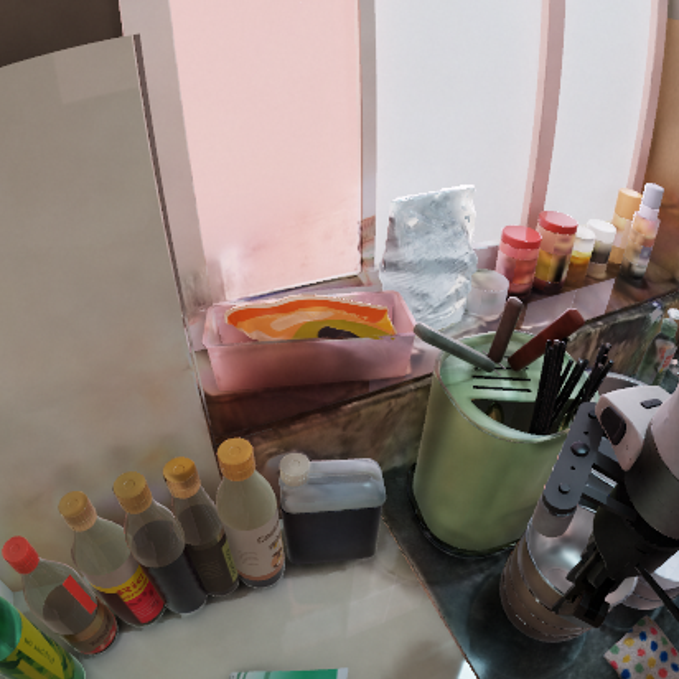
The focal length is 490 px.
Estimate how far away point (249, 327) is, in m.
0.55
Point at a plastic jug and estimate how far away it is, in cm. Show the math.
Location: (333, 529)
Edges: (281, 515), (382, 506)
Size in the image = sqrt((382 - 281)**2 + (515 - 506)**2) = 101 px
True size ~ 11.3 cm
Distance = focal length * true size / size in the image = 490 * 11.3 / 101 = 54.8 cm
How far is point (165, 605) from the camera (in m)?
0.56
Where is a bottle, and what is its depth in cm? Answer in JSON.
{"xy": [124, 587], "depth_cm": 47.6}
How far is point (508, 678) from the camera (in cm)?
45.4
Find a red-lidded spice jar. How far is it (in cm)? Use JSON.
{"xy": [518, 276], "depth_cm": 72.3}
